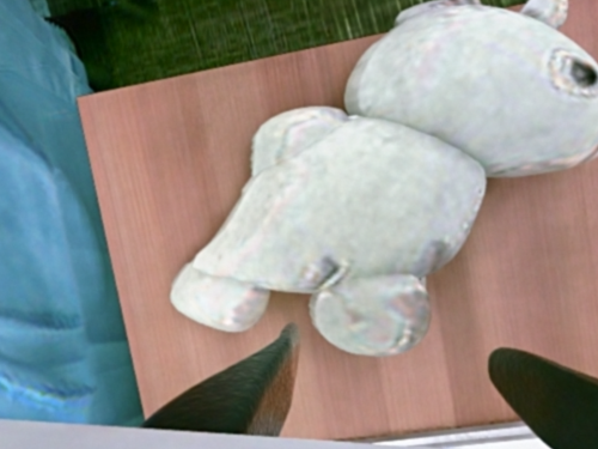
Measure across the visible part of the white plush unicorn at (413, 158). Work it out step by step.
Real size ≈ 23.2 cm
Endpoints: (245, 330), (568, 1)
Apparent size = √((568 - 245)² + (330 - 1)²) = 461 px
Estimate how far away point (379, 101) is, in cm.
17.5
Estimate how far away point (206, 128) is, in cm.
23.0
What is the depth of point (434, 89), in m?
0.159
